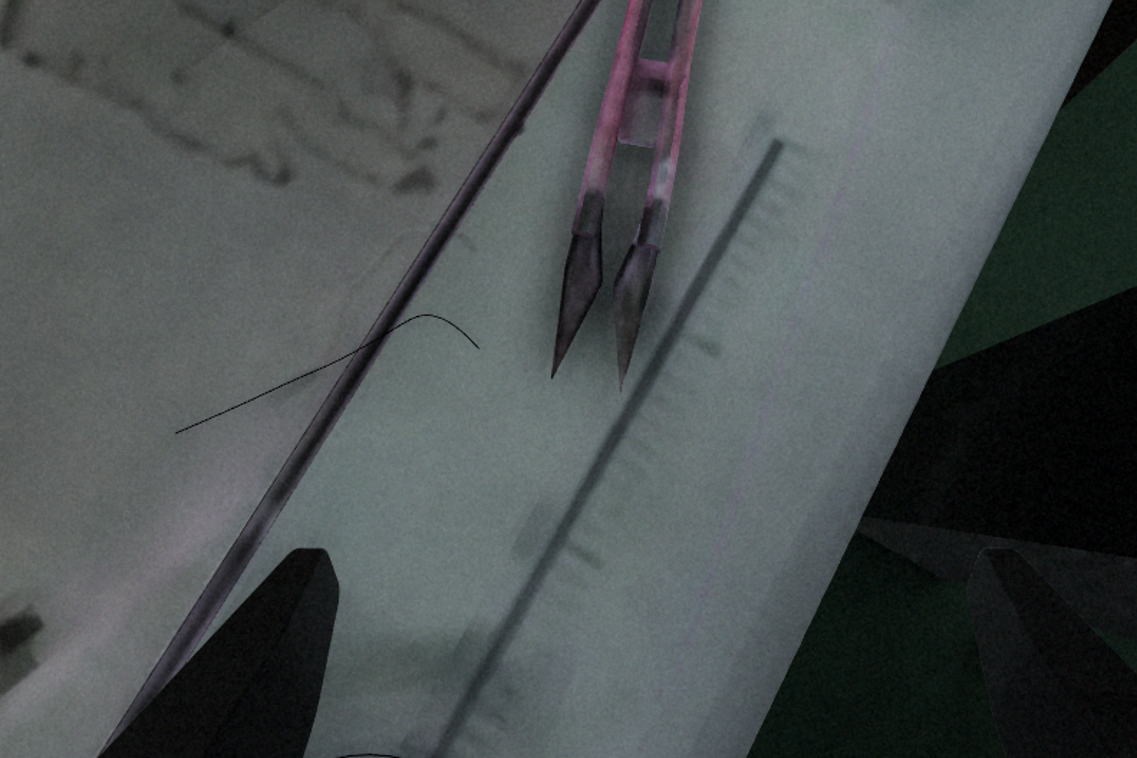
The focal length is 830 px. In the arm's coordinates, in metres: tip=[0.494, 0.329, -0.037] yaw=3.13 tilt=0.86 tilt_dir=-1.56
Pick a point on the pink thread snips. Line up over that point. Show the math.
Pink thread snips: pixel (629, 114)
Where the gripper would land: (654, 540)
Offset right in the picture: about -0.005 m
Offset up in the picture: about 0.093 m
Picture right, in the arm's axes = (cos(yaw), sin(yaw)) = (cos(3.13), sin(3.13)) = (-1.000, 0.012)
Picture up, in the arm's axes = (-sin(yaw), cos(yaw)) = (-0.012, -1.000)
Move = offset right * picture right + offset up * picture up = -0.005 * (-1.000, 0.012) + 0.093 * (-0.012, -1.000) = (0.004, -0.093) m
Goal = tip + move = (0.494, 0.329) + (0.004, -0.093) = (0.498, 0.236) m
Length of the move = sqrt(0.004^2 + (-0.093)^2) = 0.093 m
Lined up already (within 0.02 m)? 0.093 >= 0.02, so no
